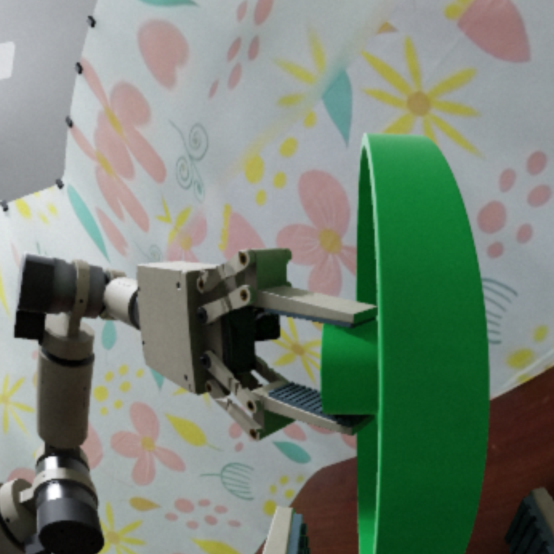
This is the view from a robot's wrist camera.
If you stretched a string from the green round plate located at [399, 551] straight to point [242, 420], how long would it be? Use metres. ~0.148 m.
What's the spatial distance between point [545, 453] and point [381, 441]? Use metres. ~0.313 m.
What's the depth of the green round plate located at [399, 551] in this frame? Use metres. ~0.061 m.
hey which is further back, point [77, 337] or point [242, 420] Point [77, 337].
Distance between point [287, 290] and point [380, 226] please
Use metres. ~0.114 m.
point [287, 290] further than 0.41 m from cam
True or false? False.
